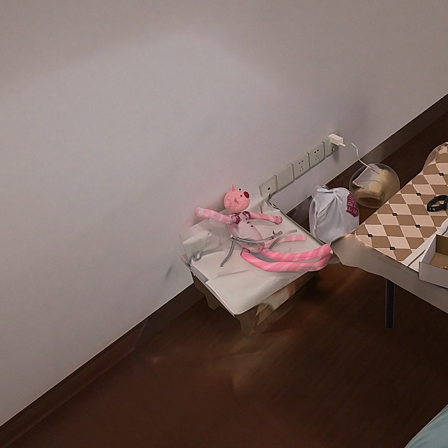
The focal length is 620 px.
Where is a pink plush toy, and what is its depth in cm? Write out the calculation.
Location: (285, 261)
Opposite edges: (240, 255), (332, 253)
Apparent size = √((332 − 240)² + (255 − 253)²) = 92 px
Actual size ≈ 32.7 cm
Distance = focal length × actual size / apparent size = 620 × 32.7 / 92 = 220.4 cm
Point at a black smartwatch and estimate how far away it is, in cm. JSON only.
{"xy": [439, 208], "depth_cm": 190.5}
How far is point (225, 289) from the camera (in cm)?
213.7
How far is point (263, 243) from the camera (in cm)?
223.0
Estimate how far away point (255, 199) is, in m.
2.37
